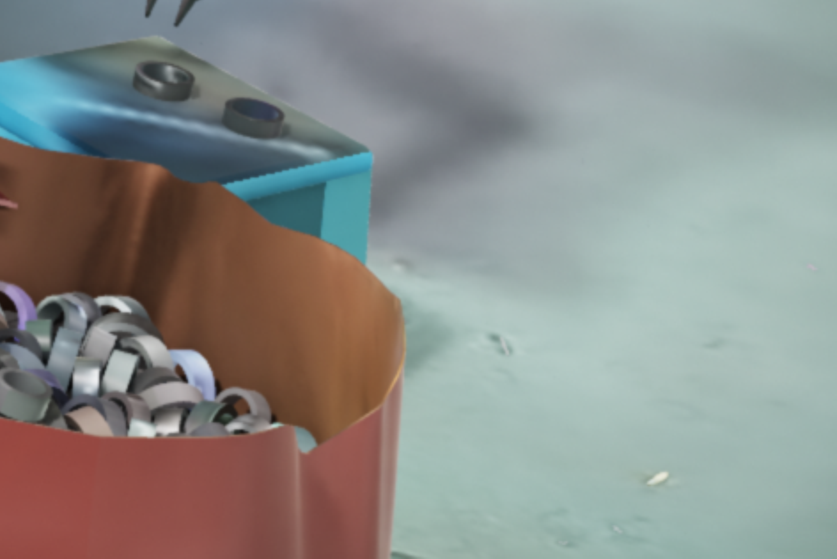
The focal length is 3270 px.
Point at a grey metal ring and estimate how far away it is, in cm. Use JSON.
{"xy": [178, 89], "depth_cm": 283.5}
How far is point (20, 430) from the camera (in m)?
1.544
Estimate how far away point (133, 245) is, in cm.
211.1
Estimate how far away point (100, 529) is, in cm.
156.2
